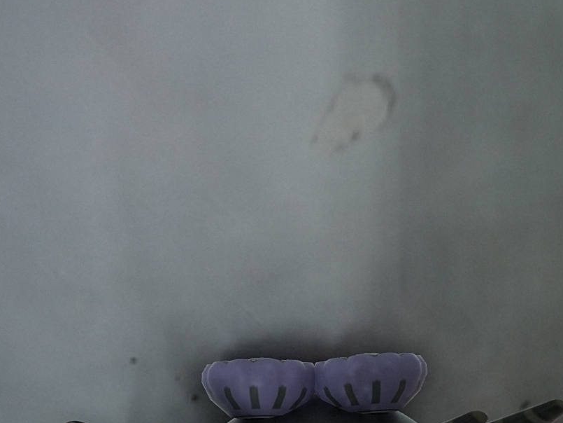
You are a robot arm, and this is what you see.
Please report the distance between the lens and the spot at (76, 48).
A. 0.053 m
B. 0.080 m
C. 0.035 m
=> B
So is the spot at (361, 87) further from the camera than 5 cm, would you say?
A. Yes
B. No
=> A
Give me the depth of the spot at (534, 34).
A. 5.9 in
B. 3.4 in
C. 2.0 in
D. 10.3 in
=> B
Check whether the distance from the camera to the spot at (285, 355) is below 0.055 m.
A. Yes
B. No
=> B
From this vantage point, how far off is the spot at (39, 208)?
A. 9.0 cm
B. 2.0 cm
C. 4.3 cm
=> A
